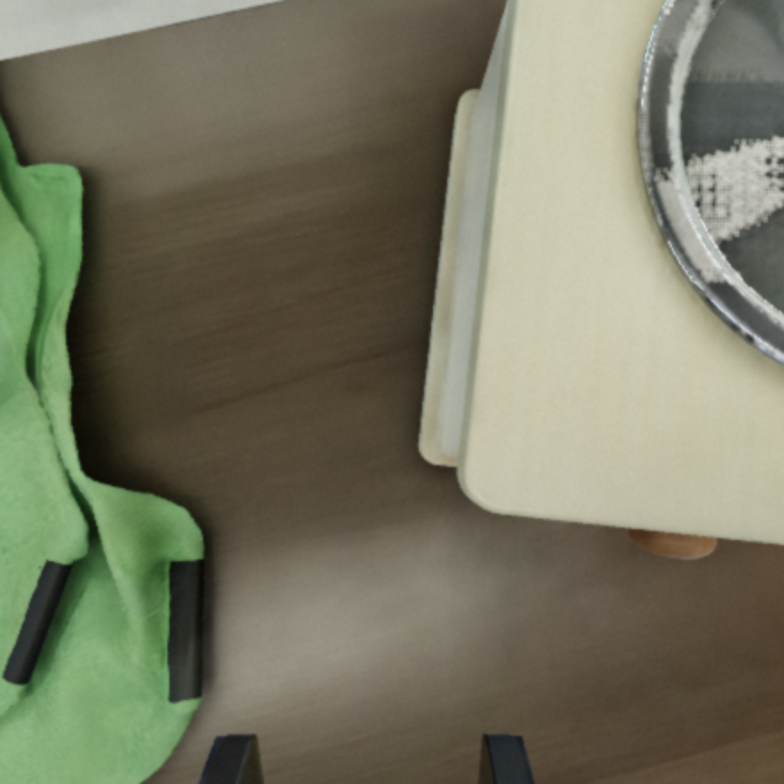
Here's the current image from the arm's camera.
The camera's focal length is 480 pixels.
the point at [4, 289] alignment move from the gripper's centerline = Left: 13.7 cm, then up: 8.6 cm
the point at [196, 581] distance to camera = 18.4 cm
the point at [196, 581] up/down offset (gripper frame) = Down: 1.9 cm
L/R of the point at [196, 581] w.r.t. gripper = Left
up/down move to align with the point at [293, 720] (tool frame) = Down: 7.6 cm
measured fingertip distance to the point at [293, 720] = 10.8 cm
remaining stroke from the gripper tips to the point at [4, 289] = 10.9 cm
